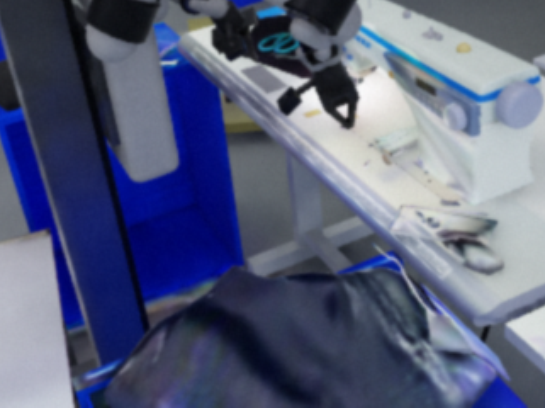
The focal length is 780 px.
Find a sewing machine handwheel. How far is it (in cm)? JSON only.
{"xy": [508, 109], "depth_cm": 116.9}
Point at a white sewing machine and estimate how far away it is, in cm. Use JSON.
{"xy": [486, 148], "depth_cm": 123.7}
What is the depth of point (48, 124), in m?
1.278
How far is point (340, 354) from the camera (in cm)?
107.1
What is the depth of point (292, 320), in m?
1.126
